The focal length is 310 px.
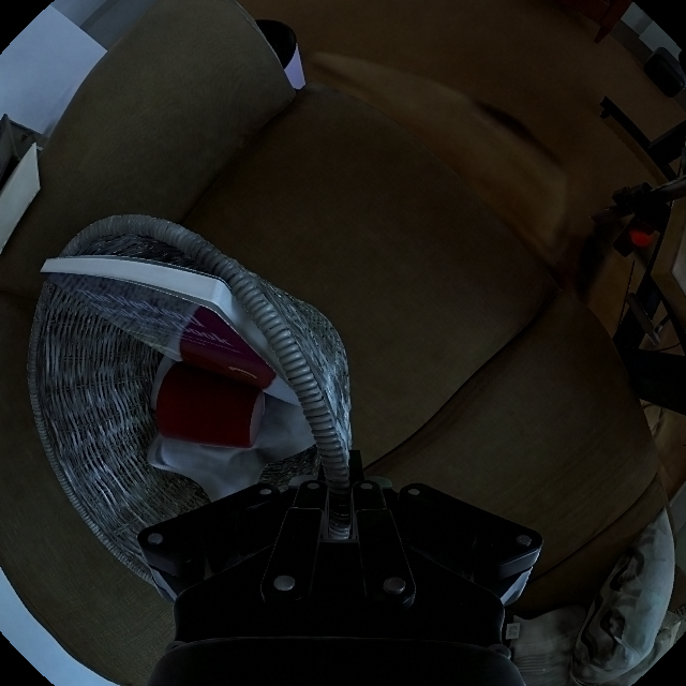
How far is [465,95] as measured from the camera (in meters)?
0.812

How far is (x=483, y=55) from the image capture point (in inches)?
30.55

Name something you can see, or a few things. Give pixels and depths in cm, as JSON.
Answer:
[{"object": "grey wicker basket", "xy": [42, 316], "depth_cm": 15.4}]

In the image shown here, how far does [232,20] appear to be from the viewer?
24.8cm

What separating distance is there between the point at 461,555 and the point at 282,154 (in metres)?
0.525

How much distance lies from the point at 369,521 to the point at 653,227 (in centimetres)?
42.8

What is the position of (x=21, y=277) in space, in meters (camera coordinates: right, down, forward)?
(-0.507, -0.104, 0.289)

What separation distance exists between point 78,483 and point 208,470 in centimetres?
13.7

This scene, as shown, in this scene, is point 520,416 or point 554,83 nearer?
point 520,416

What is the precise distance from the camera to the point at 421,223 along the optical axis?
41.0 centimetres

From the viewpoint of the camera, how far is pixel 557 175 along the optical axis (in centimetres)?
79.5

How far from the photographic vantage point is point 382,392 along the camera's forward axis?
17.58 inches

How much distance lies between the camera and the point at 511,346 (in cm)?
42.8

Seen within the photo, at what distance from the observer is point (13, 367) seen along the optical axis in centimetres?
25.1

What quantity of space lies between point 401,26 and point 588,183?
3.321 feet

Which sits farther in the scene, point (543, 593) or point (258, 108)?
point (543, 593)

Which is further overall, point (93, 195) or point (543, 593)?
point (543, 593)

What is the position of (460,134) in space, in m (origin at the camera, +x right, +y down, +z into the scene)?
(0.400, -0.710, 0.832)
